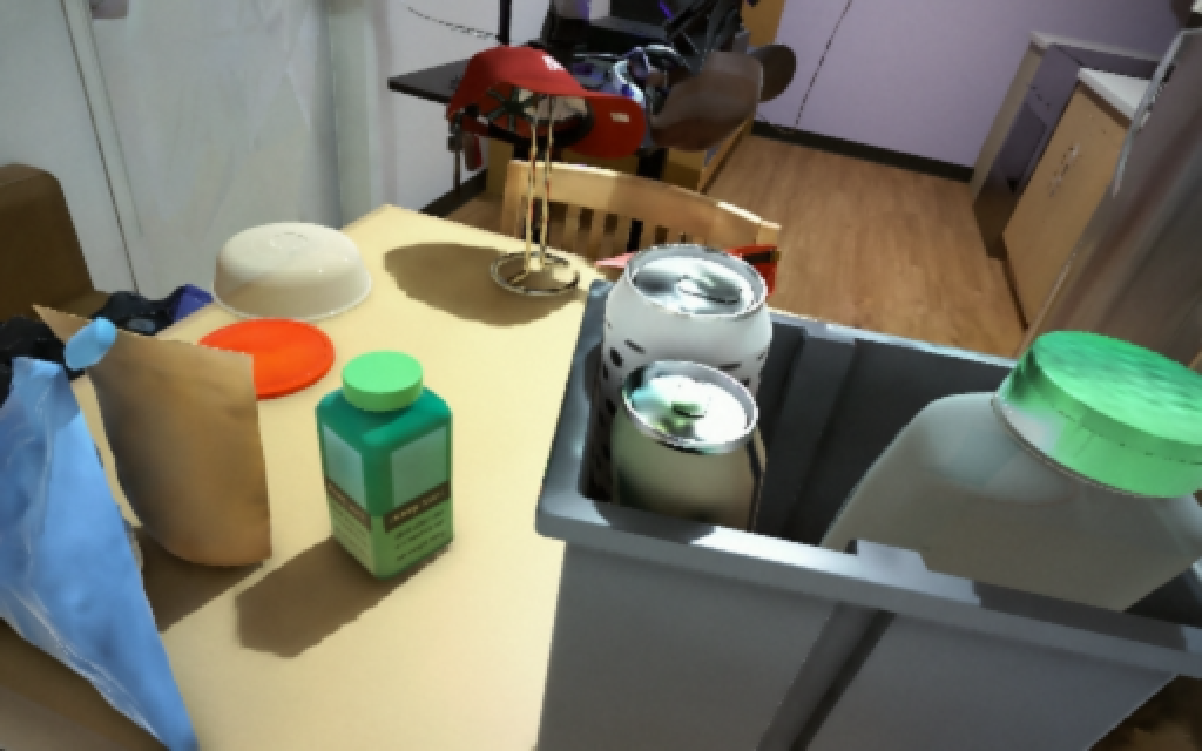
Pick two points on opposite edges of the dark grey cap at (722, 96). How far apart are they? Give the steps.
Real size ≈ 11.2 cm
Opposite edges: (708, 54), (734, 131)
Size in the image = sqrt((734 - 708)^2 + (131 - 54)^2) = 81 px
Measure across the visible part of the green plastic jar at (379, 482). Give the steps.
Real size ≈ 10.3 cm
Opposite edges: (324, 484), (452, 480)
Size in the image = sqrt((452 - 324)^2 + (484 - 480)^2) = 128 px
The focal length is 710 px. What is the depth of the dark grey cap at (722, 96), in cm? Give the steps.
Depth = focal length * real size / size in the image = 710 * 11.2 / 81 = 98.2 cm
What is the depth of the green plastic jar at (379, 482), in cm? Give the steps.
Depth = focal length * real size / size in the image = 710 * 10.3 / 128 = 57.1 cm
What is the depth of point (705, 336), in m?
0.256
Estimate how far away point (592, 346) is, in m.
0.297
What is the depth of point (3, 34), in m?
1.292
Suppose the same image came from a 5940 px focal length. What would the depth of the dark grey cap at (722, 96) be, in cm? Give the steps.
Depth = focal length * real size / size in the image = 5940 * 11.2 / 81 = 821.3 cm
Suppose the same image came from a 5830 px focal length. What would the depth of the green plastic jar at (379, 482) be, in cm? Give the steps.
Depth = focal length * real size / size in the image = 5830 * 10.3 / 128 = 469.1 cm
